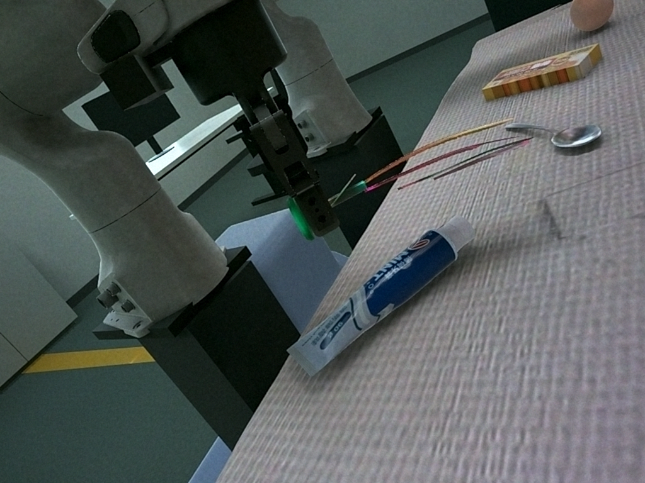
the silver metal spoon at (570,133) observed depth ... 53 cm
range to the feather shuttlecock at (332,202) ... 41 cm
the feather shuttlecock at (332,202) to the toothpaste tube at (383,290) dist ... 8 cm
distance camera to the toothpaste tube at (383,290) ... 41 cm
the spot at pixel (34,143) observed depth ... 57 cm
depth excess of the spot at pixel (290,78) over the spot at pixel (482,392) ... 64 cm
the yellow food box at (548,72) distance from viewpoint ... 69 cm
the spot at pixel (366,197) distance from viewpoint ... 102 cm
